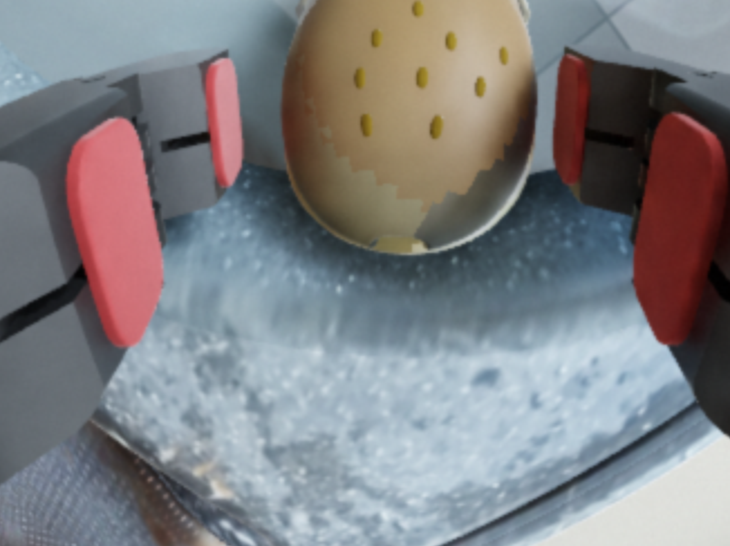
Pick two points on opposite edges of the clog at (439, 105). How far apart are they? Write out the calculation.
Actual size ≈ 7.6 cm
Edges: (280, 105), (536, 105)
Apparent size = 536 - 280 = 256 px
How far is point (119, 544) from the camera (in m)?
0.235
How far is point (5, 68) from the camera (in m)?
0.157
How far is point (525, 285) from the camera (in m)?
0.159
